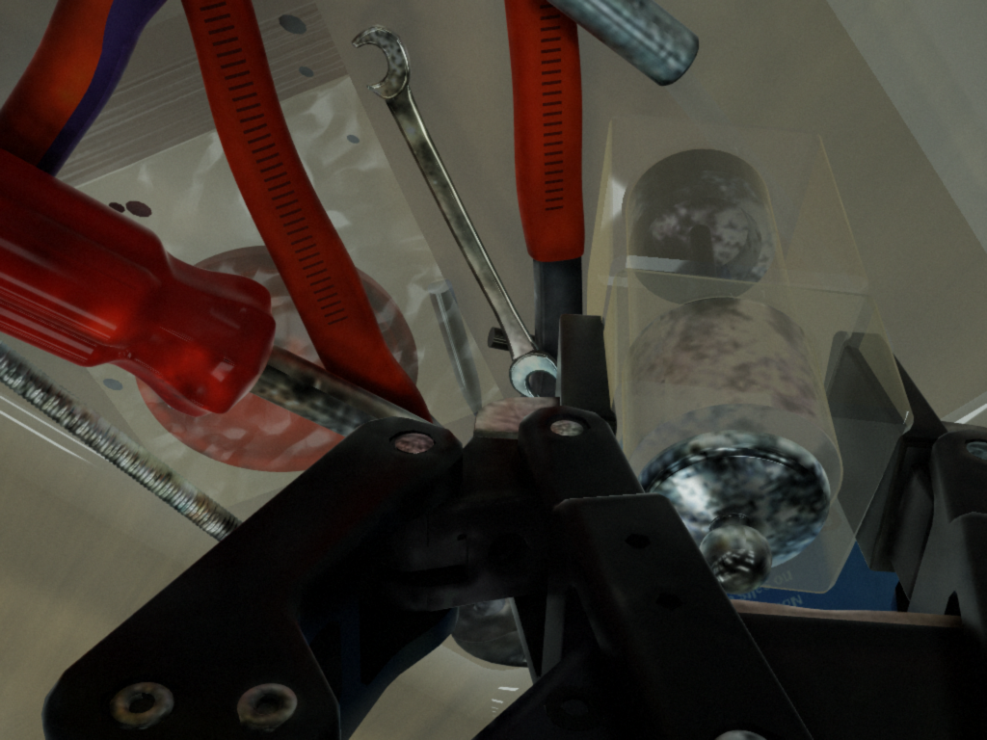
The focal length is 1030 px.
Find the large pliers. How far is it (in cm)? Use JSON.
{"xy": [237, 75], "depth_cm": 17.1}
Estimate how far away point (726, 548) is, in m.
0.135
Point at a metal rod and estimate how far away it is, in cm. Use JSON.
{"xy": [184, 500], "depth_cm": 23.9}
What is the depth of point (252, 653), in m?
0.088
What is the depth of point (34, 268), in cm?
16.4
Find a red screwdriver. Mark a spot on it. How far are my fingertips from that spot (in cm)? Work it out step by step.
Where the fingertips would meet: pixel (710, 374), depth ≈ 17.3 cm
Red screwdriver: pixel (206, 322), depth ≈ 18.3 cm
Ahead = object depth − fingertip depth = 18.3 − 17.3 = 1.0 cm
Right of the fingertips ≈ -8.8 cm
Down from the fingertips ≈ -0.9 cm
Straight-line distance = √(ahead² + right² + down²) = √(1.0² + (-8.8)² + (-0.9)²) = 8.9 cm
